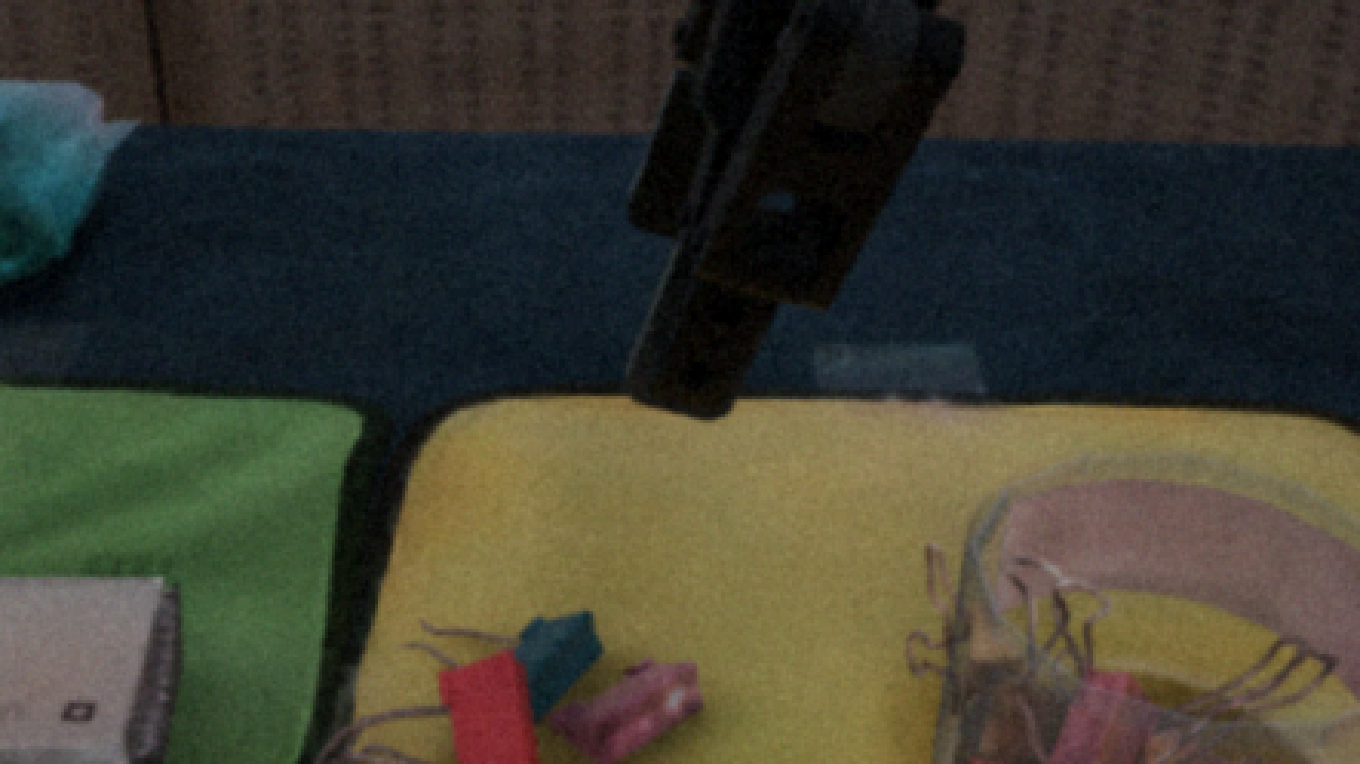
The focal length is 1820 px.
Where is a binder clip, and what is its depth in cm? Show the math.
Position in the image: (511, 759)
Edges: (316, 759), (534, 723)
Apparent size = sqrt((534 - 316)**2 + (759 - 723)**2) = 221 px
Real size ~ 4.9 cm
Distance = focal length * real size / apparent size = 1820 * 4.9 / 221 = 40.4 cm
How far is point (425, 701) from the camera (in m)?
0.437
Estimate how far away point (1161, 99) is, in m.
1.141
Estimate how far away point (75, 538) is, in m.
0.489
